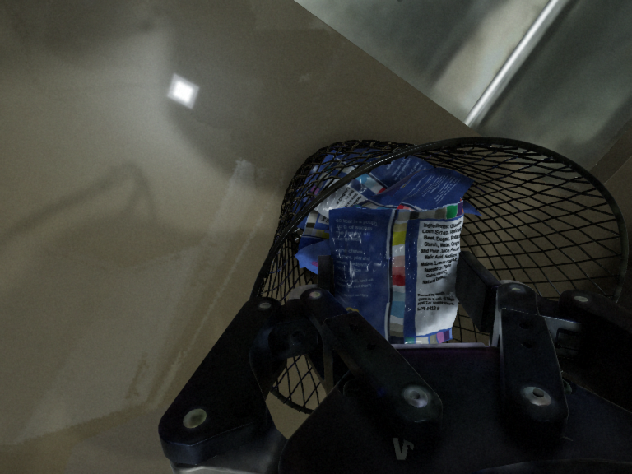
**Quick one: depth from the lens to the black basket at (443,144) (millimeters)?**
119

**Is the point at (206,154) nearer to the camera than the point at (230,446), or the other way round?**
point at (230,446)

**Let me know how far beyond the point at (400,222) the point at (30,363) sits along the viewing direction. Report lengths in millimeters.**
125

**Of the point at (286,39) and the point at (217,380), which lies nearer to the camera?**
point at (217,380)

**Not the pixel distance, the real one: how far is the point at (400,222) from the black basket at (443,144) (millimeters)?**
41

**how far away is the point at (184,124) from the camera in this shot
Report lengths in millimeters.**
204

